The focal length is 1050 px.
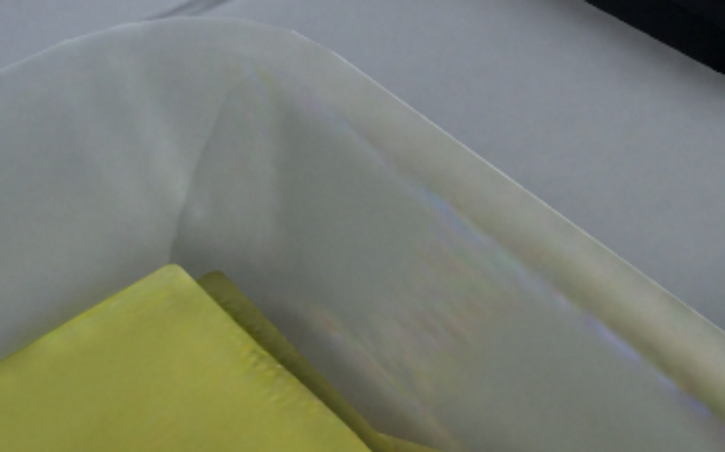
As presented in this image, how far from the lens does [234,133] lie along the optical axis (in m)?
0.158

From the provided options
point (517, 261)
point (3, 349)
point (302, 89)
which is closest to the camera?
point (517, 261)

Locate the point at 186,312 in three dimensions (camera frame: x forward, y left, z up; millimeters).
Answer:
(152, 25, -12)

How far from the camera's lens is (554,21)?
22.9 centimetres

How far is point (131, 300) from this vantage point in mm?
156

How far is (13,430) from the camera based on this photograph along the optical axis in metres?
0.142

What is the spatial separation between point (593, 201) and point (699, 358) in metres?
0.094

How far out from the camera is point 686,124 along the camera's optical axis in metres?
0.198

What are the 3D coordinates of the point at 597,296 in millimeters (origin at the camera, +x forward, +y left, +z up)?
(105, -24, -7)

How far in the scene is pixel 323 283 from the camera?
16.6cm

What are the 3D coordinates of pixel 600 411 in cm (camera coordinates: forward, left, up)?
(11.2, -2.6, -2.0)

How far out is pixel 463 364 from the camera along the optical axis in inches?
5.34

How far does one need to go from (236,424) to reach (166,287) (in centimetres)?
2.9

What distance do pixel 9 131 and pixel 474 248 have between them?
0.071 metres

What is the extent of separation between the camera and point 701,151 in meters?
0.193

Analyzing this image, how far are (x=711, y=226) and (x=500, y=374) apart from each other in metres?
0.070

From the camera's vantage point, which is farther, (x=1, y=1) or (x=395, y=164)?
(x=1, y=1)

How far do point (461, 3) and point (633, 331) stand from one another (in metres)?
0.151

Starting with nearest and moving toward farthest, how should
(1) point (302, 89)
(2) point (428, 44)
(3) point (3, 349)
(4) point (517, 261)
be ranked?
(4) point (517, 261), (1) point (302, 89), (3) point (3, 349), (2) point (428, 44)

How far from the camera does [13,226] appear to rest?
158 mm

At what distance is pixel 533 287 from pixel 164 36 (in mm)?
70

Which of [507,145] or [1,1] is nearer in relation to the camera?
[507,145]

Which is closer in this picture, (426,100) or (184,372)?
(184,372)
